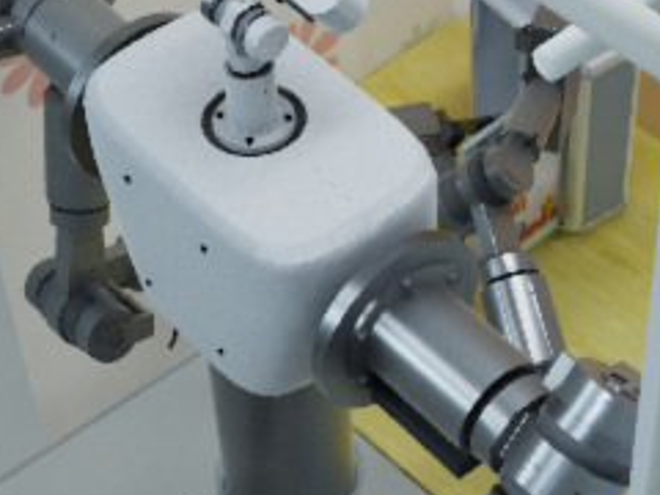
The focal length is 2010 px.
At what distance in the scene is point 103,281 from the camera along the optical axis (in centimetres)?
223.2

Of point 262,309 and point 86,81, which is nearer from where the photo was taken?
point 262,309

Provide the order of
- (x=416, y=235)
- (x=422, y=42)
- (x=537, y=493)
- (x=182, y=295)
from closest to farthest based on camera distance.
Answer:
(x=537, y=493)
(x=416, y=235)
(x=182, y=295)
(x=422, y=42)

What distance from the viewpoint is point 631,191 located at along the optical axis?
256.6 cm

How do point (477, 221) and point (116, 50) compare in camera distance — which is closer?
point (116, 50)

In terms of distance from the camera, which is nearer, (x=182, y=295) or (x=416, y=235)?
(x=416, y=235)

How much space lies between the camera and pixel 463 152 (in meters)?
2.26

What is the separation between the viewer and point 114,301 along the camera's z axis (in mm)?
2212

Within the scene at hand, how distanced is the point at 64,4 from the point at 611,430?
0.72m

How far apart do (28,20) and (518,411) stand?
66.4cm

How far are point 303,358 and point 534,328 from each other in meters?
0.35

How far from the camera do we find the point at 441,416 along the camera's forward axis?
162.8cm

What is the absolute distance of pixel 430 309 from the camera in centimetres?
165.6

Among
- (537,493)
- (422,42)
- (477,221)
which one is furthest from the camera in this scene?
(422,42)

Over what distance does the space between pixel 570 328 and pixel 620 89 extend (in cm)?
29.1

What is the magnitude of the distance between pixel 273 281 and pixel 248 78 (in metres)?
0.18

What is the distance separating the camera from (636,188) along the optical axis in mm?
2568

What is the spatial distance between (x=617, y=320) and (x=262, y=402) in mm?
653

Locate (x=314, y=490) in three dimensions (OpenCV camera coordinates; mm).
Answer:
(-15, 247, 2034)

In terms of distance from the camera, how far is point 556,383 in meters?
1.61

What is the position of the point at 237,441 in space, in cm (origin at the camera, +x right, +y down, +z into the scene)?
(-9.1, 19.2, 198.6)

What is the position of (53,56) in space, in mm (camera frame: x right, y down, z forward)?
(-264, -182, 1924)

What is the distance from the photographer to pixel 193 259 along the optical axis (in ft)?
5.68
